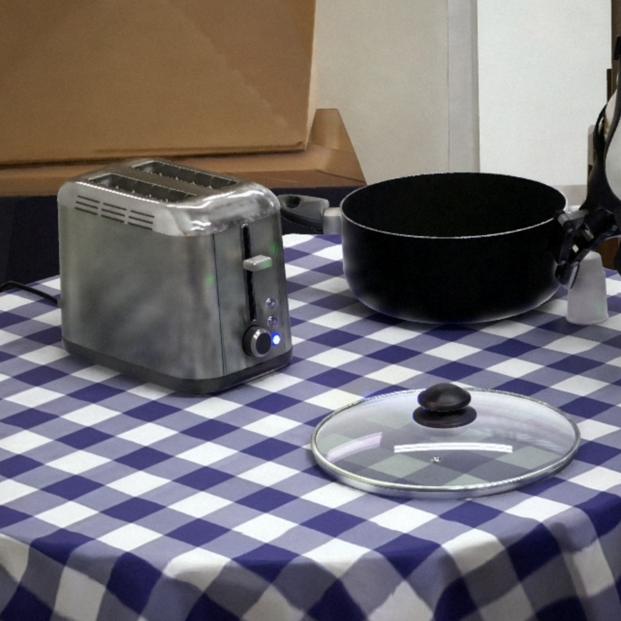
If I'm looking through this camera, how far away is the clear glass pot lid at (406, 432)? Answer in a sentence. Its depth is about 2.26 m.
If I'm looking through this camera, how far away is the point at (129, 466)? Answer in a sentence. Its depth is about 2.29 m.
If I'm looking through this camera, how far away is the silver toaster at (212, 271)? Answer in a sentence. Its depth is about 2.41 m.
If I'm looking through this camera, how far away is the black pot at (478, 221)? Answer in a sentence. Its depth is about 2.79 m.
If I'm looking through this camera, how far away is the point at (29, 574)? Answer in a sentence. Its depth is about 2.14 m.
